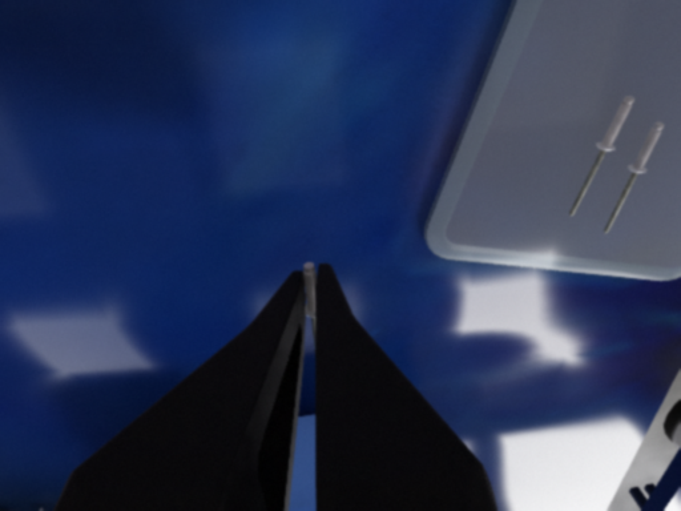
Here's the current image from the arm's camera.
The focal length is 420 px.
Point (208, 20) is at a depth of 118 mm.
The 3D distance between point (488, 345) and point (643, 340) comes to 89 mm.
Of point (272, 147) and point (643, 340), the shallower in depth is point (272, 147).
